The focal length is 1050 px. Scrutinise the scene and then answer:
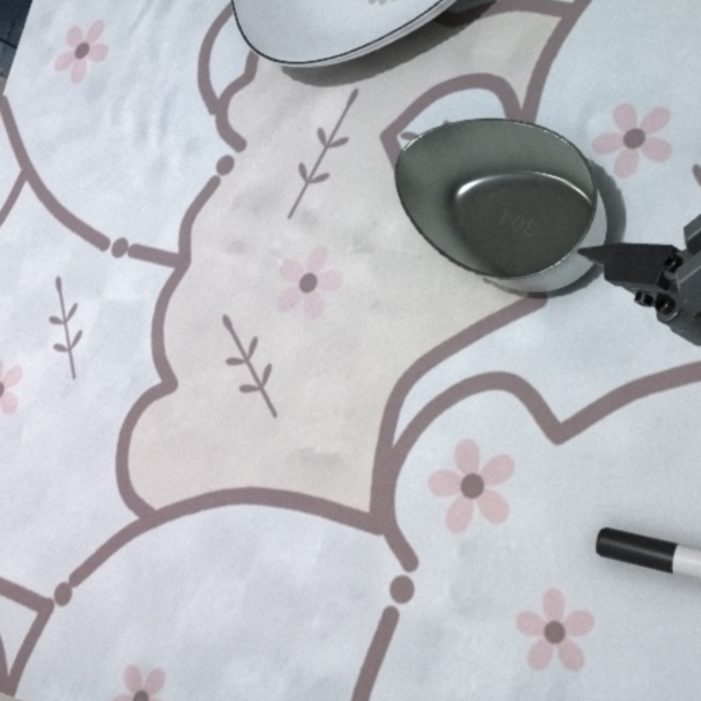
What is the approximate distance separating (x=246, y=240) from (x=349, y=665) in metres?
0.257

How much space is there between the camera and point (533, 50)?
58.2 centimetres

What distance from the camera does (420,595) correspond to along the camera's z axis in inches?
20.93

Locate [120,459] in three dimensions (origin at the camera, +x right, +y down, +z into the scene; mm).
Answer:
(-139, 66, 647)

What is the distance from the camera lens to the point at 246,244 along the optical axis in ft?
2.111

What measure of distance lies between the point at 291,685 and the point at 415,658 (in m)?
0.072

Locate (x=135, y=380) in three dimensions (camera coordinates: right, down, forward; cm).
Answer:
(-13.3, 1.8, 65.8)

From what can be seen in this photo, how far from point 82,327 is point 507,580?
13.07 inches

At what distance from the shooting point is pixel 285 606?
56.7 centimetres

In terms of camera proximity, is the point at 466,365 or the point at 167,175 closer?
the point at 466,365

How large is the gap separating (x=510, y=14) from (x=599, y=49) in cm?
6.2

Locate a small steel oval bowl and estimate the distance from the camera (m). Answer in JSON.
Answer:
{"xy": [468, 174], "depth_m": 0.575}

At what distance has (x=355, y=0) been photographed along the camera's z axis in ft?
2.121

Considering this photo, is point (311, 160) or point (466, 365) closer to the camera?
point (466, 365)

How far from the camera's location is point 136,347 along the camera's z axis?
0.664m

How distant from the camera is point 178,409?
0.636 meters

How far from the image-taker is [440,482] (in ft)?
1.778

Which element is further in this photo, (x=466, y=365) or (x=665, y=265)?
(x=466, y=365)
